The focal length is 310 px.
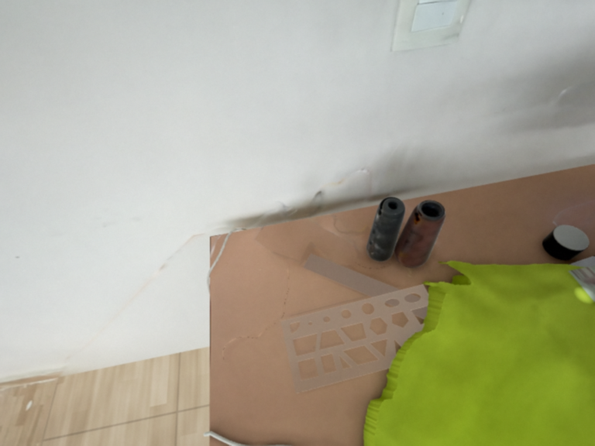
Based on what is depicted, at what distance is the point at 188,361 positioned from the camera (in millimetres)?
1144

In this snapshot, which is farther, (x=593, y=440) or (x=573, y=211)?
(x=573, y=211)

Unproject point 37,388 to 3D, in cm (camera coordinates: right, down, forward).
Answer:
(-95.0, 60.5, 112.8)

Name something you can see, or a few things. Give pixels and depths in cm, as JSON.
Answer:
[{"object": "wall switch", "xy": [407, 34], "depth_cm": 34.3}, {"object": "clear straight ruler", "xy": [358, 283], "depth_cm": 45.2}, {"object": "short black cylinder", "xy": [566, 241], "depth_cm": 43.5}, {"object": "brown cylinder", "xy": [428, 213], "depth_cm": 40.7}, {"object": "clear plastic stencil", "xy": [322, 378], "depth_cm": 38.1}, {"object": "dark grey thread spool", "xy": [386, 224], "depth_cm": 39.5}]

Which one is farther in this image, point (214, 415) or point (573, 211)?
point (573, 211)

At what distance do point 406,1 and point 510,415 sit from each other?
16.37 inches

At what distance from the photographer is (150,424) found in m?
1.035

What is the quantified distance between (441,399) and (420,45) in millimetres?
392

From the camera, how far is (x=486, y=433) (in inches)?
11.09

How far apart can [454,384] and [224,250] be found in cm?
36.0

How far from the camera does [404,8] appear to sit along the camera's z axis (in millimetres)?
323

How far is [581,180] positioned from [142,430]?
53.53 inches

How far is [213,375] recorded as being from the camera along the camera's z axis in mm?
396

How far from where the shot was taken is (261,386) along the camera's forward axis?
0.384 meters

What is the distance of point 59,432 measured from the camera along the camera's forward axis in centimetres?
104.1

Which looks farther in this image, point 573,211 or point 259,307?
point 573,211

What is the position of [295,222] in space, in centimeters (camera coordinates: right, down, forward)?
(-0.3, -0.1, 52.9)

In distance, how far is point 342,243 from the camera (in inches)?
19.58
